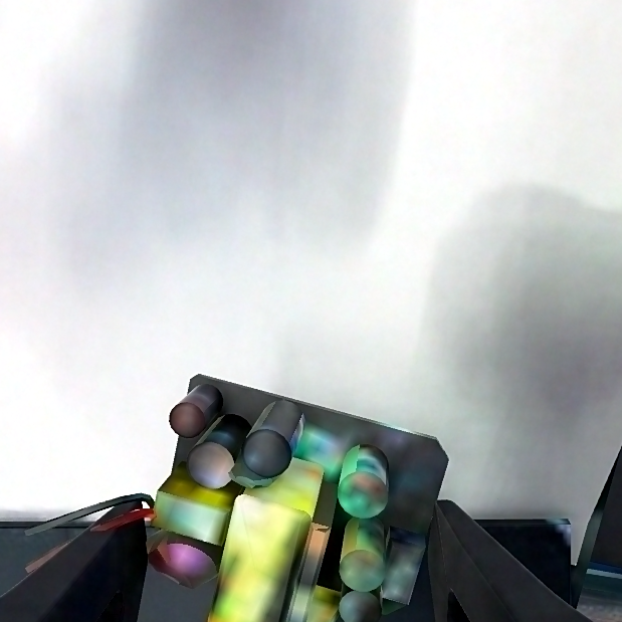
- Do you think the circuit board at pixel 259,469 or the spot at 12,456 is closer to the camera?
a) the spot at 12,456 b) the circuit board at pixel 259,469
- b
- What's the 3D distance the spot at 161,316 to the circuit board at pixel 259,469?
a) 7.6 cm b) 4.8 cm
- a
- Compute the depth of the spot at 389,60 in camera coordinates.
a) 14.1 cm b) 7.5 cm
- a
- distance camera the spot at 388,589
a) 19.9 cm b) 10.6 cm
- b
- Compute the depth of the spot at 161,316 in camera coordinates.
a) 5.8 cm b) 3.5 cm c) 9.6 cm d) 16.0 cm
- d
